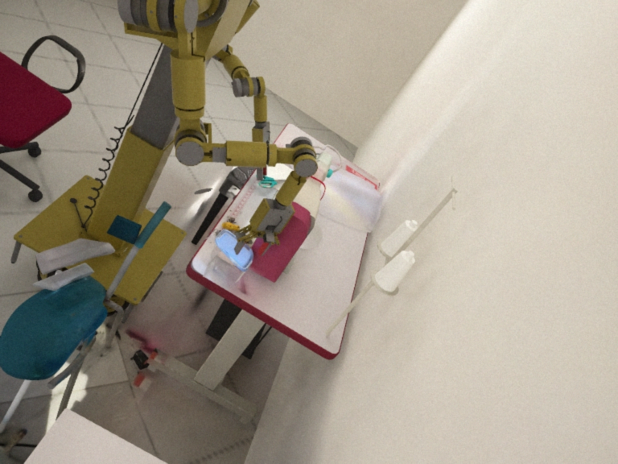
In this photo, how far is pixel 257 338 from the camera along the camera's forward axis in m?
2.44

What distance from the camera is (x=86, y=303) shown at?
68.04 inches

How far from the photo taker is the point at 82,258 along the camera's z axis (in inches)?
69.37

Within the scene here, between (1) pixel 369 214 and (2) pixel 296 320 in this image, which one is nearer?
(2) pixel 296 320

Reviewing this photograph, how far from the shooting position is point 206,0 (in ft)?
4.45

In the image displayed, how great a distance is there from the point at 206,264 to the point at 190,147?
43.1cm

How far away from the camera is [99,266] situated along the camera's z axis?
2.02 meters

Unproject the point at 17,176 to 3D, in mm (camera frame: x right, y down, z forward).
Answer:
(-1306, -247, 2402)

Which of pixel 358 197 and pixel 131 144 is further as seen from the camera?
pixel 358 197

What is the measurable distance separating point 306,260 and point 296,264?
0.187ft

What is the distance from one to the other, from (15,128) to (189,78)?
1.15 m

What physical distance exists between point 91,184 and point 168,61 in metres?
0.88

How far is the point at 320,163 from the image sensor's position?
6.406 ft

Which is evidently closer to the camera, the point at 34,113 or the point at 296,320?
the point at 296,320

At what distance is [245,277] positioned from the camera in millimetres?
1699

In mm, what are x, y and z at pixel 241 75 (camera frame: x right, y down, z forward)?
(-244, -561, 1922)

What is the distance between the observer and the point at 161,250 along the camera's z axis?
2245 mm
